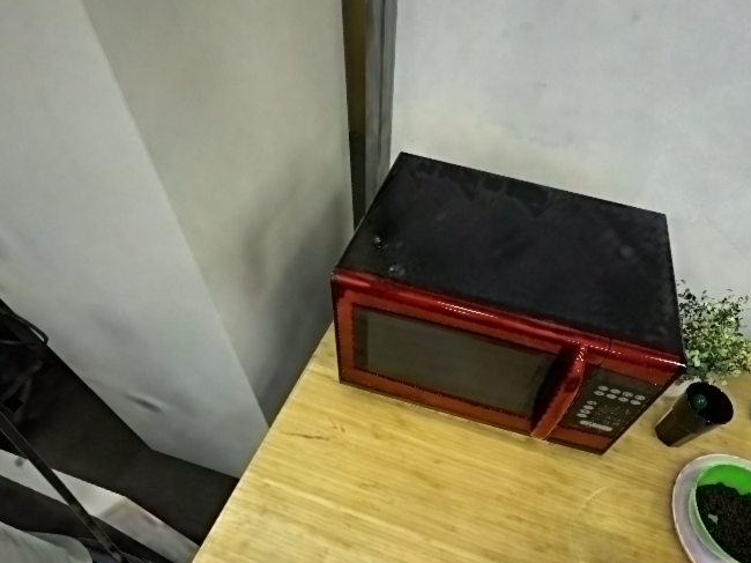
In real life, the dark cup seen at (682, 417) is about one hundred forty-one millimetres long.
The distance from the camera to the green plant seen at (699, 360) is seven hundred sixty-seven millimetres.
